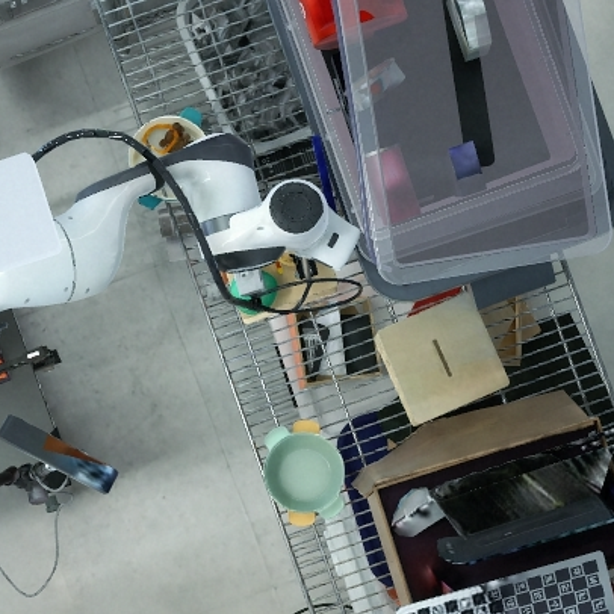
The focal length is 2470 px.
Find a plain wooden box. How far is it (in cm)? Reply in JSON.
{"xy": [460, 357], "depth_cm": 358.4}
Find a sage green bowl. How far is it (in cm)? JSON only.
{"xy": [291, 465], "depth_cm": 365.8}
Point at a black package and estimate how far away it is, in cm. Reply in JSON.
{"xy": [572, 492], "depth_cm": 340.8}
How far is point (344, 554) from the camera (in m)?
4.091
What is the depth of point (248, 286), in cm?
338.6
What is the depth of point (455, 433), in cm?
360.3
